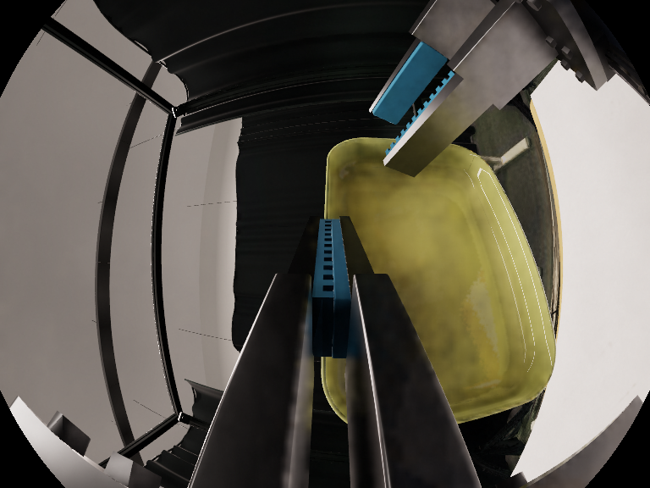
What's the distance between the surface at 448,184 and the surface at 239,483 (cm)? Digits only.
14.1
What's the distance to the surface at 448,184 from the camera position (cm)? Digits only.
12.0
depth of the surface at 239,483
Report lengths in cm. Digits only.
1.1
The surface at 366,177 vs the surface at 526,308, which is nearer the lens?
surface at 526,308
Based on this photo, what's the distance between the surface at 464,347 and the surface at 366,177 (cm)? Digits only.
9.3
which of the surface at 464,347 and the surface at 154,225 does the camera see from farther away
surface at 154,225
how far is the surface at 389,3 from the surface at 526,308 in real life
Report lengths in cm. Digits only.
145.6
